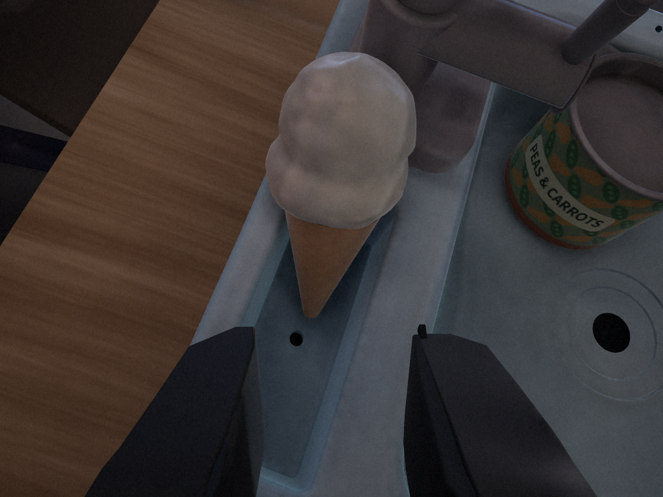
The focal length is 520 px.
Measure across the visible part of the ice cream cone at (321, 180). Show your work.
Real size ≈ 3.9 cm
Endpoints: (265, 165), (396, 202)
Size in pixels = sqrt((396 - 265)^2 + (202 - 165)^2) = 136 px
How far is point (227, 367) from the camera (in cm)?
8.2
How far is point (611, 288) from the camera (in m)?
0.24
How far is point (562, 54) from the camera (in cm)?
14.1
